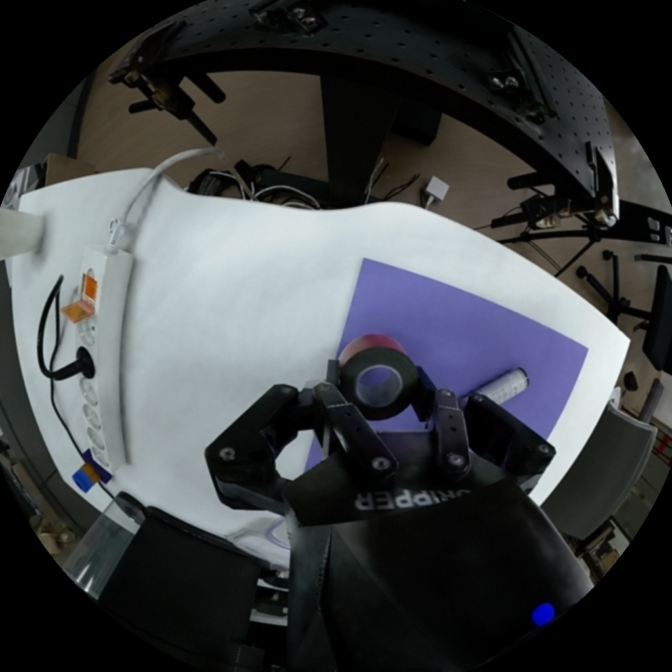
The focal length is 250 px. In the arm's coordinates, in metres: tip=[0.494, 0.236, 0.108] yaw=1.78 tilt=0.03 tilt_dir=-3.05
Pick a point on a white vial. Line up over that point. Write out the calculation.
White vial: pixel (515, 384)
Going straight down, the gripper lands at: (366, 355)
Gap right in the picture ≈ 0.148 m
Gap up in the picture ≈ -0.013 m
Picture right, in the arm's axes = (cos(yaw), sin(yaw)) = (cos(1.78), sin(1.78)) = (-0.208, 0.978)
Picture up, in the arm's axes = (-sin(yaw), cos(yaw)) = (-0.978, -0.208)
Move = gap right × picture right + gap up × picture up = 0.148 × (-0.208, 0.978) + (-0.013) × (-0.978, -0.208) = (-0.018, 0.147) m
Target = tip + move = (0.494, 0.236) + (-0.018, 0.147) = (0.476, 0.383) m
Distance to move = √((-0.018)² + 0.147²) = 0.148 m
Lined up already (within 0.02 m)? 0.148 ≥ 0.02, so no
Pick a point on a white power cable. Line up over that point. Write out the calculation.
White power cable: pixel (214, 151)
Going straight down, the gripper lands at: (366, 355)
Gap right in the picture ≈ -0.185 m
Gap up in the picture ≈ 0.208 m
Picture right, in the arm's axes = (cos(yaw), sin(yaw)) = (cos(1.78), sin(1.78)) = (-0.208, 0.978)
Picture up, in the arm's axes = (-sin(yaw), cos(yaw)) = (-0.978, -0.208)
Move = gap right × picture right + gap up × picture up = -0.185 × (-0.208, 0.978) + 0.208 × (-0.978, -0.208) = (-0.165, -0.224) m
Target = tip + move = (0.494, 0.236) + (-0.165, -0.224) = (0.329, 0.012) m
Distance to move = √((-0.165)² + (-0.224)²) = 0.278 m
Lined up already (within 0.02 m)? 0.278 ≥ 0.02, so no
